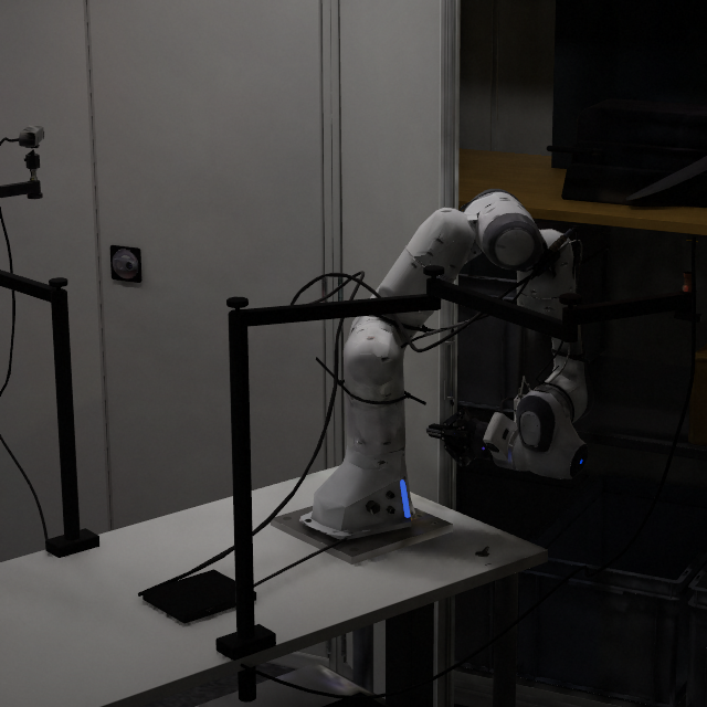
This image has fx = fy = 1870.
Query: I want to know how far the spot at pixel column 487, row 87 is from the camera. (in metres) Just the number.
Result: 4.73
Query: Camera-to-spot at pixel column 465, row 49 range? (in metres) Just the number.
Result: 4.73
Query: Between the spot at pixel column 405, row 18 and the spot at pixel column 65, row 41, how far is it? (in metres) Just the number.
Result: 1.09
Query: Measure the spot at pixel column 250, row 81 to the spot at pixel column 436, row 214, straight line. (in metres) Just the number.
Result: 1.04
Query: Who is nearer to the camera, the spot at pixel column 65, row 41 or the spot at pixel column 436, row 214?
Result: spot at pixel column 436, row 214
